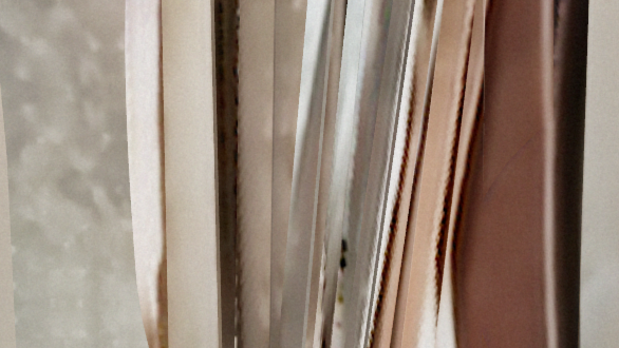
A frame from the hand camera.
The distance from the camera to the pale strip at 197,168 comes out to 0.417 m.
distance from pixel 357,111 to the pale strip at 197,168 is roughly 0.071 m
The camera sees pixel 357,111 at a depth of 0.431 m.
